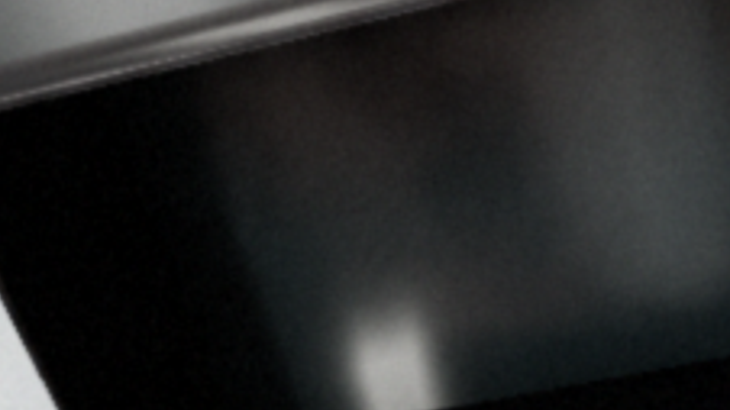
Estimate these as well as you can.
camera to the point at (402, 79) distance pls
Use millimetres. Use a full sentence.
From the lens, the point at (402, 79) is about 160 millimeters away.

the point at (172, 11) or the point at (379, 353) nearer to camera
Use a full sentence.
Comparing the point at (172, 11) with the point at (379, 353), the nearer to the camera is the point at (172, 11).

What distance is the point at (240, 243) from the camera at in millimetres? Tell me briefly.
The point at (240, 243) is at a depth of 177 millimeters.

